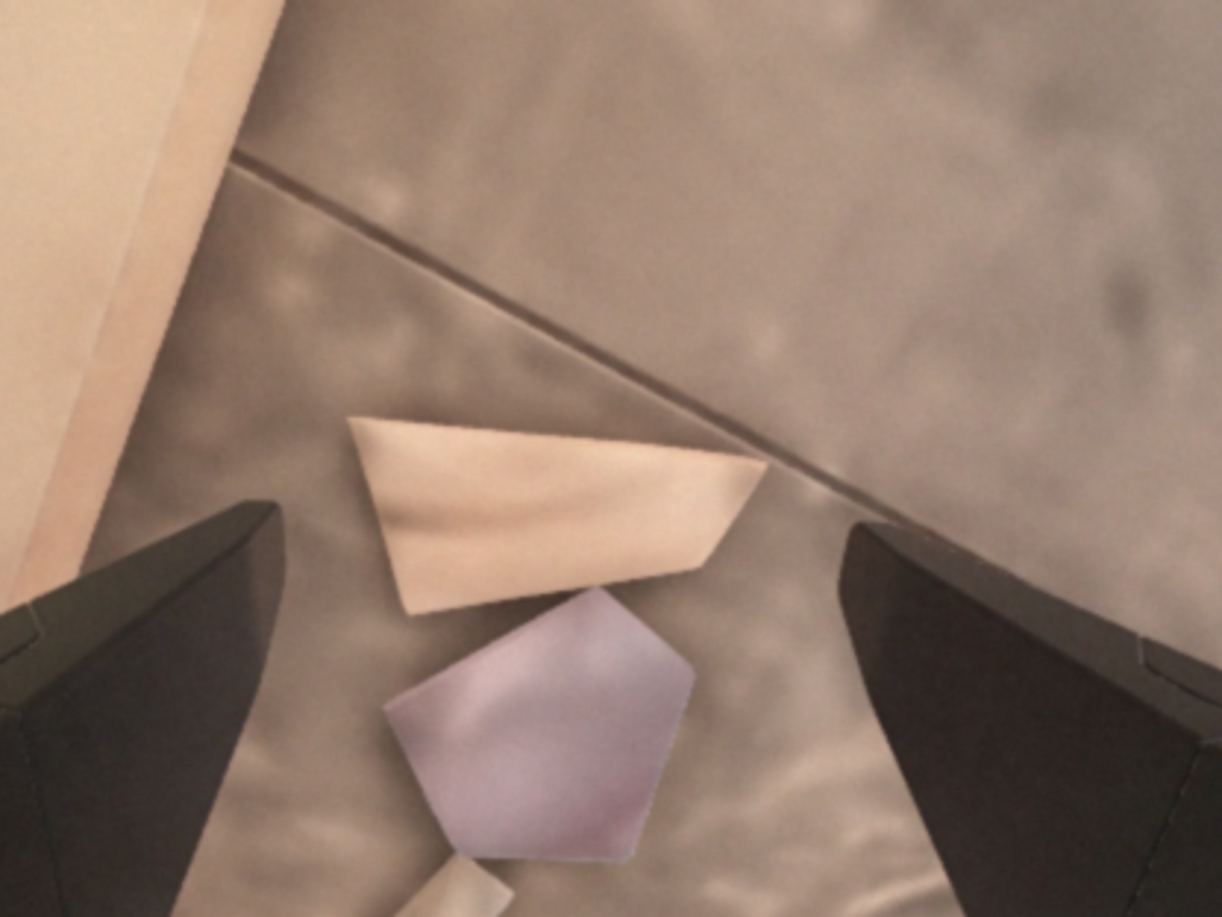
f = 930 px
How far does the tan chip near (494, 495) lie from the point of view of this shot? Around 129 millimeters.
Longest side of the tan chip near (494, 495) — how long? Best guess, 49 millimeters.
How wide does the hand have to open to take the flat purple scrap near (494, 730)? 48 millimeters wide.
